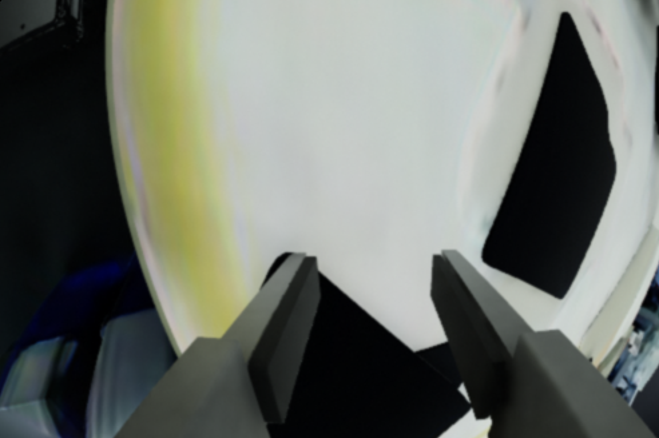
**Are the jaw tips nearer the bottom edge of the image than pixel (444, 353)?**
No.

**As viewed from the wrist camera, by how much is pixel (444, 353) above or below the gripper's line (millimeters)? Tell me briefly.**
Moving 57 mm down aligns it.

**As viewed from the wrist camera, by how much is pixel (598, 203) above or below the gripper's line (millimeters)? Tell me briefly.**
Moving 12 mm up aligns it.

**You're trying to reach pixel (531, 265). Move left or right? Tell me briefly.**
Right, I think.

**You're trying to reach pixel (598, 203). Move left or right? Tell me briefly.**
I'd say right.

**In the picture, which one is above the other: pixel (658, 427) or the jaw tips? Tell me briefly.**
The jaw tips appear above pixel (658, 427) in the picture.

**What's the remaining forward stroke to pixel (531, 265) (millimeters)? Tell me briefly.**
Roughly 62 mm ahead of the tips.

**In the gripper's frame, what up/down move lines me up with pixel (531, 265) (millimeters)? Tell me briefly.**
Move the gripper 20 mm down.

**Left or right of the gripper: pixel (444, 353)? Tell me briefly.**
Right, no doubt.

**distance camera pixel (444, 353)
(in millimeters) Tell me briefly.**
Estimated at 138 mm.

